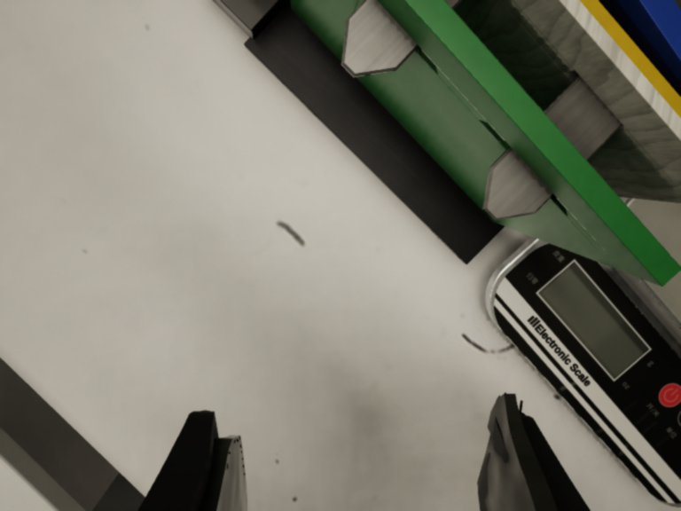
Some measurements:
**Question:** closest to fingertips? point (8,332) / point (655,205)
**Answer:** point (655,205)

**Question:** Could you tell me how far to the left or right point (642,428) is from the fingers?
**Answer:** 128 mm to the right

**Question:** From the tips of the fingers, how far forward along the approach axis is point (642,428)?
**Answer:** 99 mm

